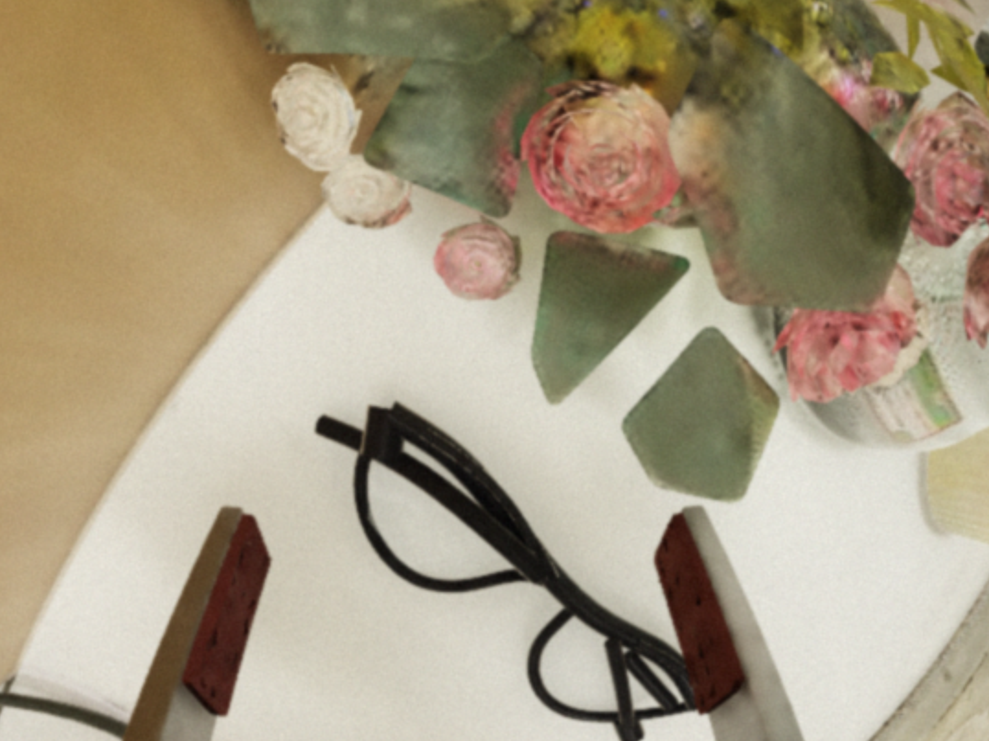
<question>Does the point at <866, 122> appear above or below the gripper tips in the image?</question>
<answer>above</answer>
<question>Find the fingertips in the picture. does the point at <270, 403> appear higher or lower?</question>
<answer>higher</answer>
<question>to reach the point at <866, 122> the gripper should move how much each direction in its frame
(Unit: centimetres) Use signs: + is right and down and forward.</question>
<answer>8.0, -9.0, 1.8</answer>
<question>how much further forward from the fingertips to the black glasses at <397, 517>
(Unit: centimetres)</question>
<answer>2.2</answer>
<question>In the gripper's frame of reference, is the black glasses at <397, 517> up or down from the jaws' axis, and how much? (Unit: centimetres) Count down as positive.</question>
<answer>1.6</answer>
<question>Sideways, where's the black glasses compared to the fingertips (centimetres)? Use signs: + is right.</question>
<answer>-1.7</answer>
